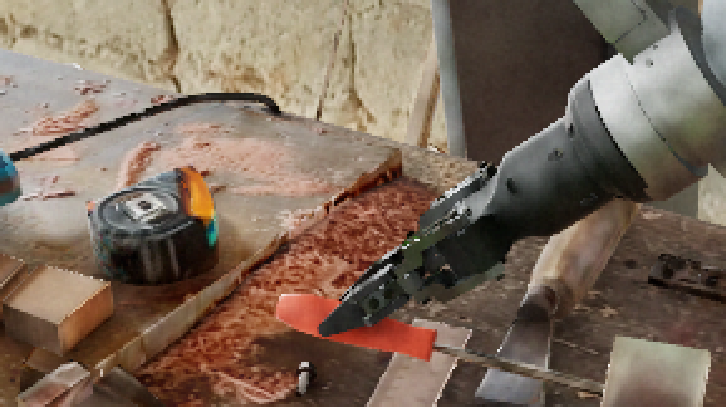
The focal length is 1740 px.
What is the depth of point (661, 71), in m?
0.82
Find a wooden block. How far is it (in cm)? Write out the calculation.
Location: (38, 315)
Opposite edges: (5, 298), (105, 323)
Size in pixels = √((105 - 5)² + (323 - 298)²) = 103 px
Actual size ≈ 6.3 cm
Distance from the camera = focal length · actual size / size in pixels = 1740 · 6.3 / 103 = 106.4 cm
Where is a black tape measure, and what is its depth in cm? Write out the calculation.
Location: (167, 229)
Opposite edges: (93, 253), (215, 212)
Size in pixels = √((215 - 93)² + (253 - 212)²) = 129 px
Actual size ≈ 8.4 cm
Distance from the camera = focal length · actual size / size in pixels = 1740 · 8.4 / 129 = 113.3 cm
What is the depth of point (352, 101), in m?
2.76
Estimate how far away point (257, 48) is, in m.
2.83
